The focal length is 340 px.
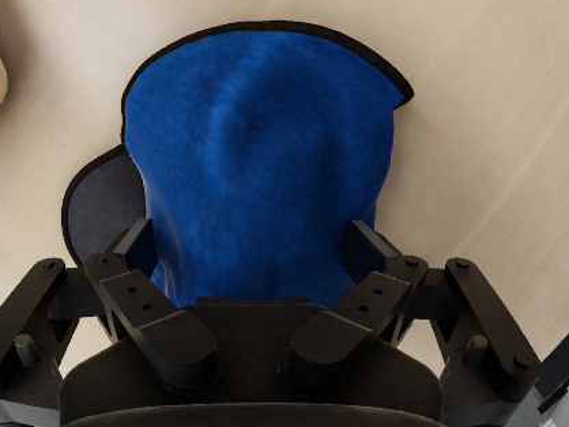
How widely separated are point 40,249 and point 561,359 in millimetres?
620

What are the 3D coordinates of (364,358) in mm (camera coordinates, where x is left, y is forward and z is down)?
(-18, 70, 32)

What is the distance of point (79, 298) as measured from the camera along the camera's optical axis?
9.5 cm

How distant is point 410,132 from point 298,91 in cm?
7.8

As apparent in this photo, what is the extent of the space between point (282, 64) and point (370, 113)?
0.138 ft

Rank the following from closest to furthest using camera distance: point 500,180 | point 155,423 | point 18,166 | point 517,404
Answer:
point 155,423
point 517,404
point 18,166
point 500,180

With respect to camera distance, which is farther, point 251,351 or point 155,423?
point 251,351

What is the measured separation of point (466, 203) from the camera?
0.19 meters

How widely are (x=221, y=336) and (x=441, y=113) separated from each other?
165mm

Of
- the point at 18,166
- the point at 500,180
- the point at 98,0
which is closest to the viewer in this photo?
the point at 98,0

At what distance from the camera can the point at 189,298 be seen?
112mm

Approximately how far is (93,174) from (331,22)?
14.6 centimetres

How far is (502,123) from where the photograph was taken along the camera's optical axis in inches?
7.01

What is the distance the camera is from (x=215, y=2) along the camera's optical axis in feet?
0.46

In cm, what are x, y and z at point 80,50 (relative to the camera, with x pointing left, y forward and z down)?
(10.5, 13.9, -8.5)

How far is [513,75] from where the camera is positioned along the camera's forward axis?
0.550ft

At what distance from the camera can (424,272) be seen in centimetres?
10.2

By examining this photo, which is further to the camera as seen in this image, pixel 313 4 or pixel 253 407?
pixel 313 4

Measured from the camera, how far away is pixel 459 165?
0.18 m

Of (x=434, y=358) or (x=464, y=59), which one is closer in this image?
(x=464, y=59)

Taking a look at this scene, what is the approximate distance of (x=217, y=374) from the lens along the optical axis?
62 mm

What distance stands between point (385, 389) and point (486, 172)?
17.7 centimetres

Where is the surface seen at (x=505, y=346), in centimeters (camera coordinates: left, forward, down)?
(-5.6, 6.8, 3.3)
